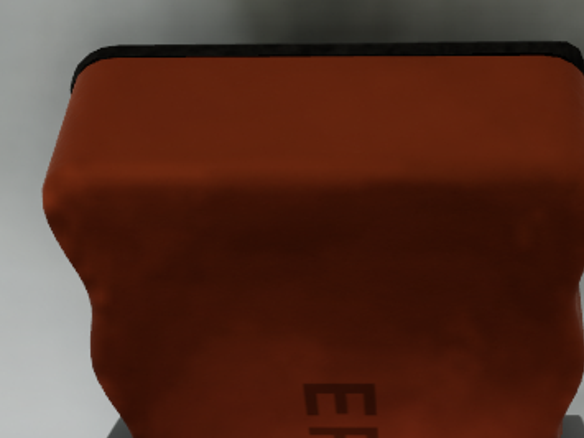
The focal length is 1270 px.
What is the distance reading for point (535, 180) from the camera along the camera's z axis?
11.9 centimetres

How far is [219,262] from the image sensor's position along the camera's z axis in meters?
0.130

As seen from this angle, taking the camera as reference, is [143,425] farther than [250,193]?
Yes

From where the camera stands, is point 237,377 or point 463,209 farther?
point 237,377

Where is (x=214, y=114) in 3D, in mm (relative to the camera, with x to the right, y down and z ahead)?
(-8, -10, 128)

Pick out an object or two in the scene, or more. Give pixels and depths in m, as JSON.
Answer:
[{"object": "orange eraser", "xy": [415, 346], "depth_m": 0.136}]

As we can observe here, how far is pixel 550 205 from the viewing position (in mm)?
121

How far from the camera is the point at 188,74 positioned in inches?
5.22

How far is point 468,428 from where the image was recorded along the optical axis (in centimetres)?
14.6

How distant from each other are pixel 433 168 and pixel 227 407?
4.3 centimetres

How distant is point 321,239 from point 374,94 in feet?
0.051

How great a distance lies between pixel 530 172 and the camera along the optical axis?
119mm

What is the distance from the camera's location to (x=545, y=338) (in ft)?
0.439

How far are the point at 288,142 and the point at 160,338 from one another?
0.094 ft

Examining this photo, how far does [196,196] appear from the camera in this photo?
4.87 inches

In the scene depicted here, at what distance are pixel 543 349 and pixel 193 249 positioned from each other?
1.54 inches

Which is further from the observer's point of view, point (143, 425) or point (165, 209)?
point (143, 425)

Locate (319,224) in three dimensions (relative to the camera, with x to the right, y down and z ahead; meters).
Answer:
(0.003, 0.001, 0.125)
